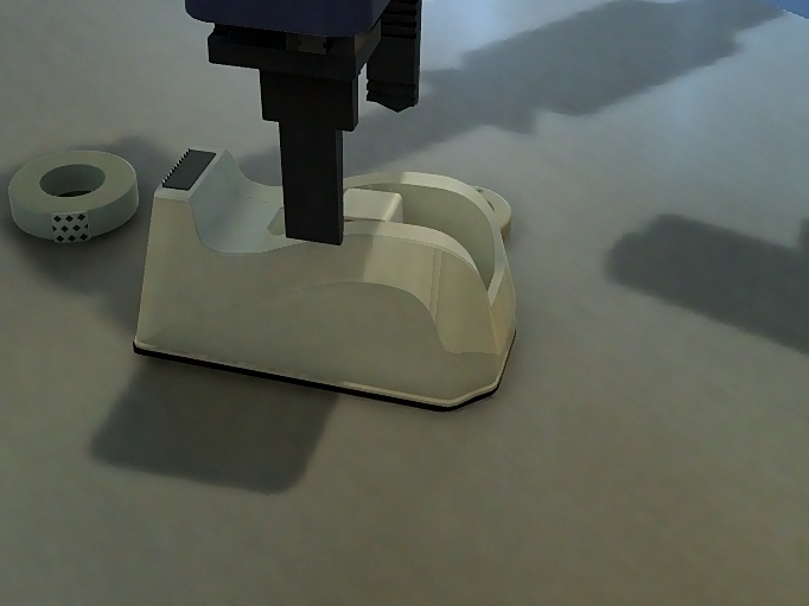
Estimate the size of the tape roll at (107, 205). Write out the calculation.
Physical span ≈ 4.6 cm
Edge pixels: (10, 205), (137, 187)
Span in pixels = √((137 − 10)² + (205 − 187)²) = 128 px
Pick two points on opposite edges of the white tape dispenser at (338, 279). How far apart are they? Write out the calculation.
Physical span ≈ 11.7 cm
Edge pixels: (147, 252), (515, 304)
Span in pixels = √((515 − 147)² + (304 − 252)²) = 372 px
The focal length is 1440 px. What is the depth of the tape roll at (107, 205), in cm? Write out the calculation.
Distance from the camera = focal length × physical span ÷ span in pixels = 1440 × 4.6 ÷ 128 = 51.7 cm
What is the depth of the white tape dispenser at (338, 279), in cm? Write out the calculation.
Distance from the camera = focal length × physical span ÷ span in pixels = 1440 × 11.7 ÷ 372 = 45.3 cm
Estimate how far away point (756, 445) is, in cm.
42.4
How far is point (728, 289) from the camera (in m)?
0.494
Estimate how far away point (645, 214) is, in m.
0.537
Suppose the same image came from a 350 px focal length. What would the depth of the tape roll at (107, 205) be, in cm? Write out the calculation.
Distance from the camera = focal length × physical span ÷ span in pixels = 350 × 4.6 ÷ 128 = 12.6 cm
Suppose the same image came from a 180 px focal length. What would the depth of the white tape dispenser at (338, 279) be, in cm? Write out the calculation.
Distance from the camera = focal length × physical span ÷ span in pixels = 180 × 11.7 ÷ 372 = 5.7 cm
